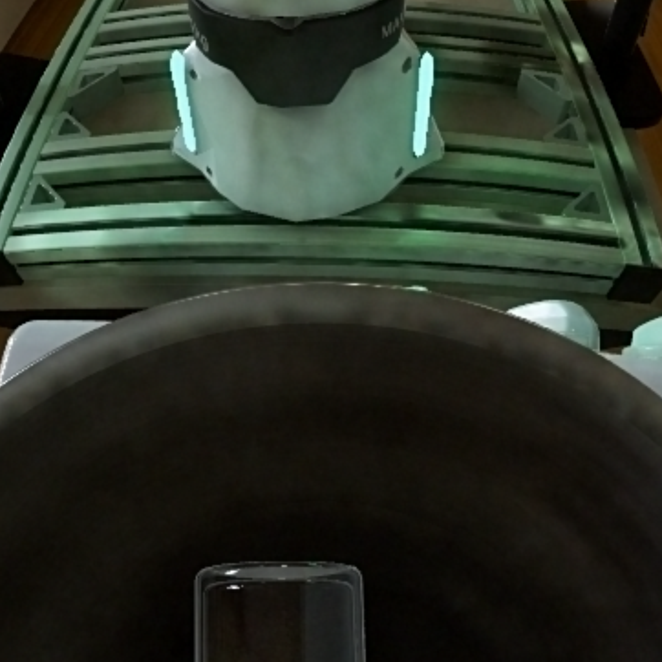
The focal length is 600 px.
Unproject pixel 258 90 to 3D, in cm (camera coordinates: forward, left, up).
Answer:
(30.3, 3.6, 12.9)

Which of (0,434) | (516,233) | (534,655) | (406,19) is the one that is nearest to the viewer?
(0,434)

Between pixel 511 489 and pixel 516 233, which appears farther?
pixel 516 233

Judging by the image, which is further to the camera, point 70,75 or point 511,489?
point 70,75

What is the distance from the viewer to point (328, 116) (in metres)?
0.319

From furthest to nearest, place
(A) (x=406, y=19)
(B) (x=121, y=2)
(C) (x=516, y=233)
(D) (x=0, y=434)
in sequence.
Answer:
(B) (x=121, y=2) → (A) (x=406, y=19) → (C) (x=516, y=233) → (D) (x=0, y=434)

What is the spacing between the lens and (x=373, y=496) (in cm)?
14.2

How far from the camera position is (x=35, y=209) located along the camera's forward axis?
1.307 feet

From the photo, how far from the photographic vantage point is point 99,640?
0.429ft

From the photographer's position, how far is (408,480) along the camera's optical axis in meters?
0.136

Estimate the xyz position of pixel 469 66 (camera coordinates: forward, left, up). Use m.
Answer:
(0.481, -0.120, 0.231)

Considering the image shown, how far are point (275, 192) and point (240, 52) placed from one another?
0.101 meters

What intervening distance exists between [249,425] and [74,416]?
0.125 ft

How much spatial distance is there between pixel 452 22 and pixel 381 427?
50.6 cm

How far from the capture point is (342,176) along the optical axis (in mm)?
358

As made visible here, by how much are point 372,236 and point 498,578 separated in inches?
10.54

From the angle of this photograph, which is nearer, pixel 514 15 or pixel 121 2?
pixel 514 15

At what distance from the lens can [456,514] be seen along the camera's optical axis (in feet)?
0.450

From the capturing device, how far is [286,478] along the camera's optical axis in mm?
139

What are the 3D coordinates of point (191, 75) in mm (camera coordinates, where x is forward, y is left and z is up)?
(338, 81, 157)

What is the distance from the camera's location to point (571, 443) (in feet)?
0.331

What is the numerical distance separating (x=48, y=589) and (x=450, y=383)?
99mm

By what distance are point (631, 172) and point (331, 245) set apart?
9.62 inches
